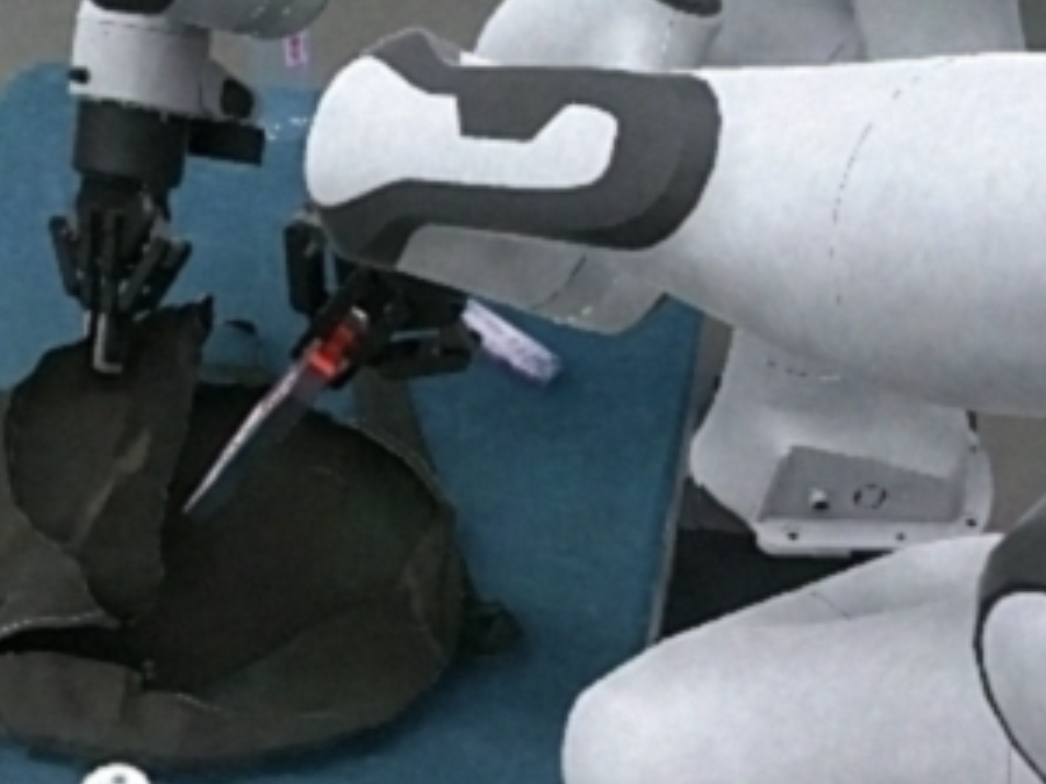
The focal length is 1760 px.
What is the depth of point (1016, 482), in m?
2.44
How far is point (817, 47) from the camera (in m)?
1.07
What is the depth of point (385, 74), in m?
0.72
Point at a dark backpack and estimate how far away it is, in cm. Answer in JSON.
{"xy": [231, 615], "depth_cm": 128.3}
